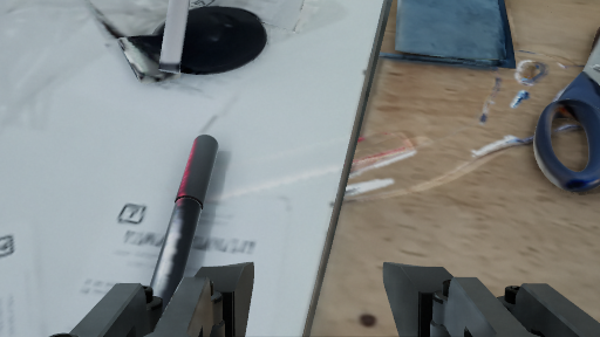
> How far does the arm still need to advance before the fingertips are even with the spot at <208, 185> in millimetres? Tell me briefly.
It's 113 mm.
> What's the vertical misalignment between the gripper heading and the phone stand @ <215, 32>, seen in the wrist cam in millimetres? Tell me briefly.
That's 118 mm up, gripper frame.
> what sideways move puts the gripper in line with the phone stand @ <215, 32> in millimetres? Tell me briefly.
Probably 71 mm left.
